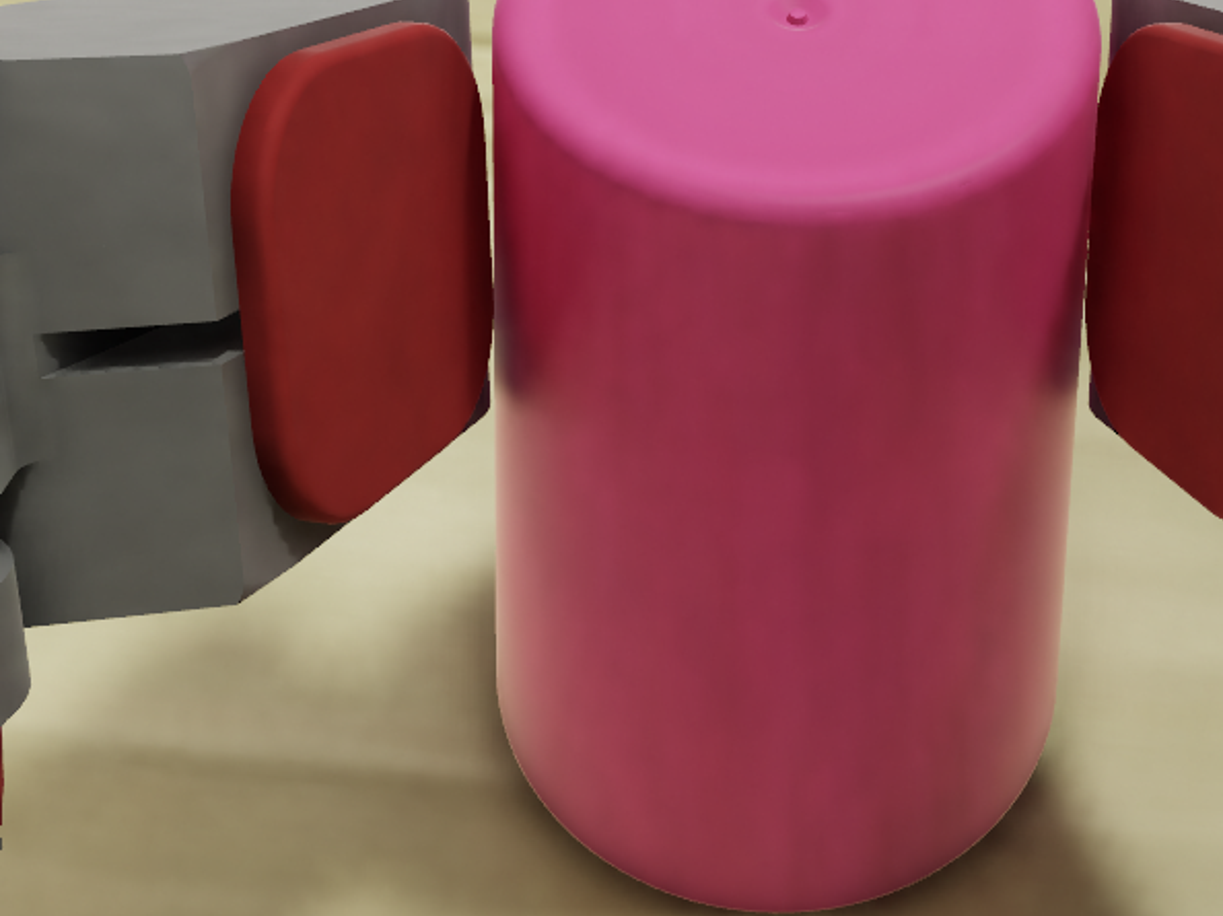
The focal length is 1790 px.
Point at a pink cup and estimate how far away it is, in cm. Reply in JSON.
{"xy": [721, 593], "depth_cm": 13.9}
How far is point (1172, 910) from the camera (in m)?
0.174
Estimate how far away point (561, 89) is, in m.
0.120
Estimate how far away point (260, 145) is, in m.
0.105
